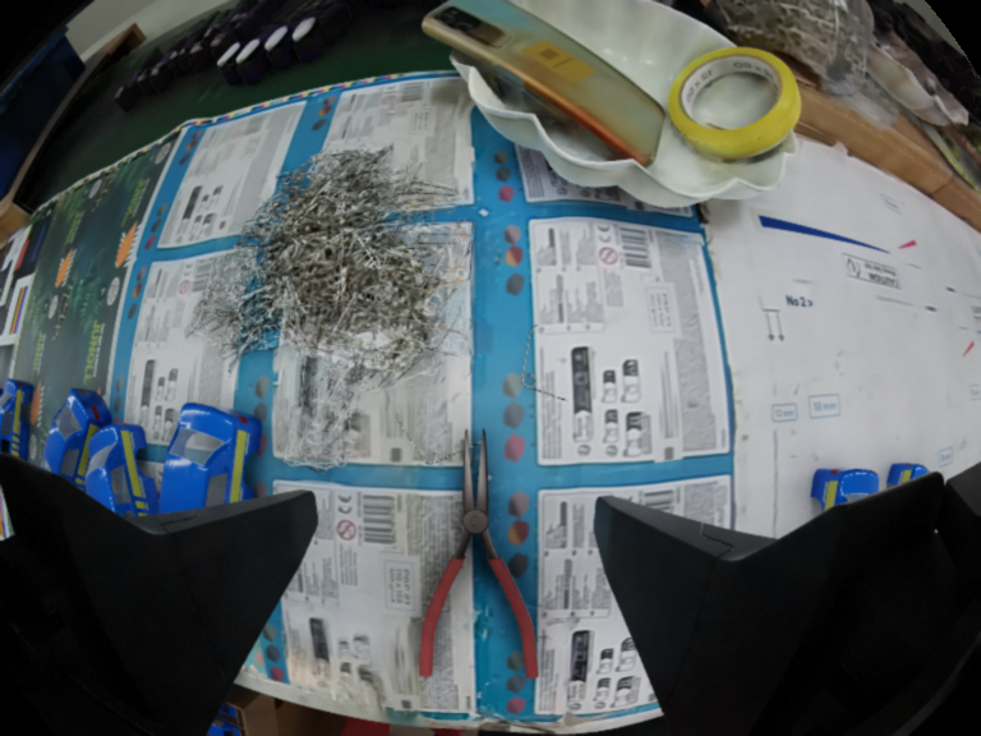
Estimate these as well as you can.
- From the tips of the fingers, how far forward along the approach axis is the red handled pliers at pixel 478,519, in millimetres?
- Around 72 millimetres to go.
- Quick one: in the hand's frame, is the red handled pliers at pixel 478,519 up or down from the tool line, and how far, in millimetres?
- Shift 35 millimetres down.
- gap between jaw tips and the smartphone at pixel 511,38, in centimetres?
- 24.6 centimetres in a straight line.
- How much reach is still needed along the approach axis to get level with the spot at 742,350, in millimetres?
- Around 100 millimetres forward.
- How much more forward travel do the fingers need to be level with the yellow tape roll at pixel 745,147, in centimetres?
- Still 10.0 centimetres.
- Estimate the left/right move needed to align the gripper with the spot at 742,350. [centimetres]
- 15.5 centimetres to the right, roughly.
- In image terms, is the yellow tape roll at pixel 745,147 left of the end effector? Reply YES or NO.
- NO
